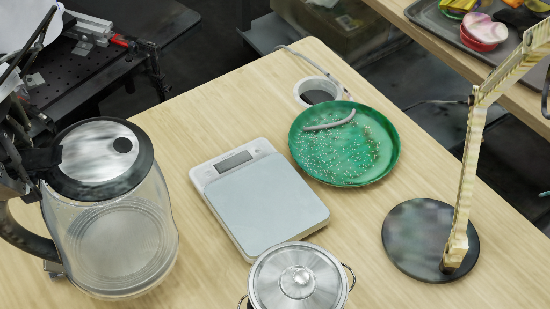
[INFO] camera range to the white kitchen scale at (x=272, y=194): 96 centimetres
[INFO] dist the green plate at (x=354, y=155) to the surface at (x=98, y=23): 59 centimetres
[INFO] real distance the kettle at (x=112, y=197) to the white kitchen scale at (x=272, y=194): 34 centimetres
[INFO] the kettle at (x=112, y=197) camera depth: 67 centimetres
